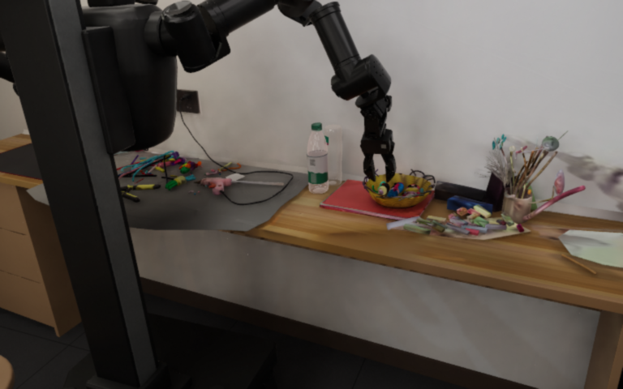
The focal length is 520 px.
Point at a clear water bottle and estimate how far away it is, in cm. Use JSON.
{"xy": [315, 173], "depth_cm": 164.5}
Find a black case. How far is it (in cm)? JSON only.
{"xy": [477, 194], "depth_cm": 151.9}
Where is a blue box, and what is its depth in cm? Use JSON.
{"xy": [455, 200], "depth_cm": 149.1}
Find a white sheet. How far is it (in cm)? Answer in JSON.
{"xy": [586, 244], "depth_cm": 131.0}
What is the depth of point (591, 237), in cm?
134.2
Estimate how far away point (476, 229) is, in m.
1.376
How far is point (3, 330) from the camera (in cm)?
230.2
